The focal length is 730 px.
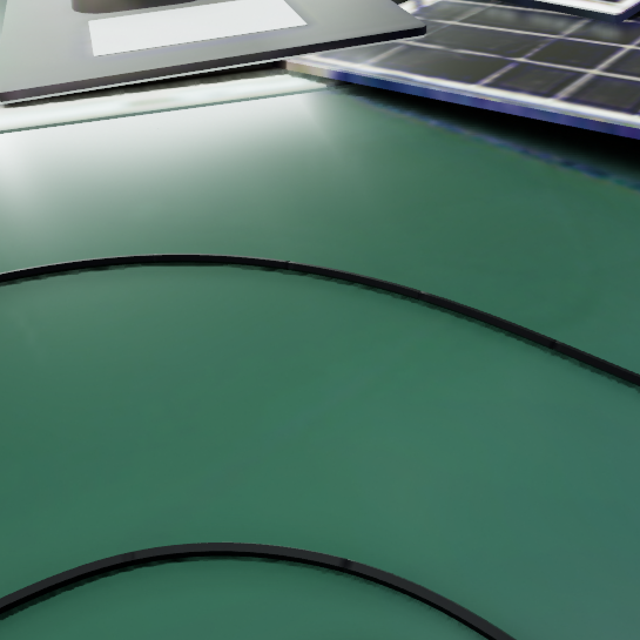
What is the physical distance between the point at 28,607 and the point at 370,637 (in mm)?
55

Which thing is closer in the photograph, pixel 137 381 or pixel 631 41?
pixel 137 381

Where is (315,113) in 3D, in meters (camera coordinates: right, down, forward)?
(-0.001, -0.074, 0.272)

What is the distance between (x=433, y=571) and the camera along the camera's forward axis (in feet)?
0.390

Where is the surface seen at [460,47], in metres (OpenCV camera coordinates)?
(0.056, -0.106, 0.289)

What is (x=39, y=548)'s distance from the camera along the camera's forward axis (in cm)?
12.9

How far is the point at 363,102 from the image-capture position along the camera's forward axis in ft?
0.913

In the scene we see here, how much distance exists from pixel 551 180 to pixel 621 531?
132 mm

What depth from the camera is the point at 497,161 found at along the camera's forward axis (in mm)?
237

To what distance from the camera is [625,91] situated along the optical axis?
9.27 inches

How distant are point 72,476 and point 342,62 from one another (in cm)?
20.1

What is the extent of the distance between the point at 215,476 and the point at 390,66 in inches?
7.55

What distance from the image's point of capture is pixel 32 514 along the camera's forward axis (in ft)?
0.443

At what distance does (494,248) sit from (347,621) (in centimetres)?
11.6

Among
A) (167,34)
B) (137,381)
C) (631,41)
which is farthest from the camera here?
(167,34)

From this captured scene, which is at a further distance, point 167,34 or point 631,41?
point 167,34

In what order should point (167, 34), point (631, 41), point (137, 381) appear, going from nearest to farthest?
1. point (137, 381)
2. point (631, 41)
3. point (167, 34)

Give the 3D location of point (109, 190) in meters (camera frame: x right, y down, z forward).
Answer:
(-0.062, -0.038, 0.231)

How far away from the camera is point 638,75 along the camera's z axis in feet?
0.807

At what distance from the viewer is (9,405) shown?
0.519 ft

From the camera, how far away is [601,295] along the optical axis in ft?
0.580

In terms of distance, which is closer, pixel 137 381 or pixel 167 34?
pixel 137 381
